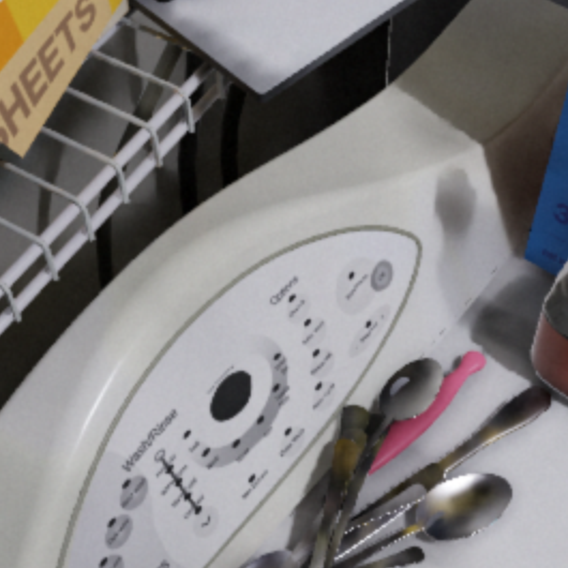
The spot at pixel (268,61) vs the spoon @ (408,397), which is nearer the lens? Reply in plain English.
Answer:
The spot at pixel (268,61) is closer.
How much further from the camera does the spot at pixel (354,365) appear to be than the spot at pixel (20,472)? Reply in plain English.
Answer:
14.6 cm.
Depth estimate for the spot at pixel (427,148), please. Reply in plain English.
Answer:
Roughly 81.9 cm.
